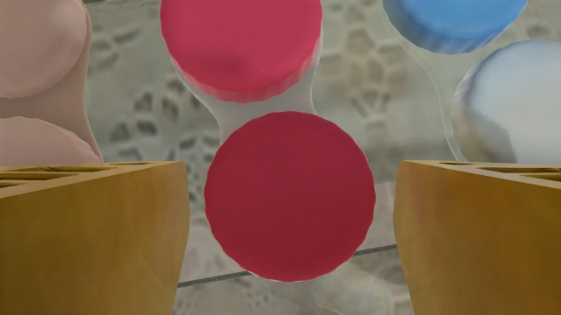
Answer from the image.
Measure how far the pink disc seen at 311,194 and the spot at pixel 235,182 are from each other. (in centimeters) 1.2 cm
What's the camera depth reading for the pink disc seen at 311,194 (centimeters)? 7.8 cm
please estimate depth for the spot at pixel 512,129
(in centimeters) 8.3 cm
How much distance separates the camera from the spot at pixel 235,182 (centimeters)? 7.9 cm
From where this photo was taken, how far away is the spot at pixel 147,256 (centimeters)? 6.8 cm
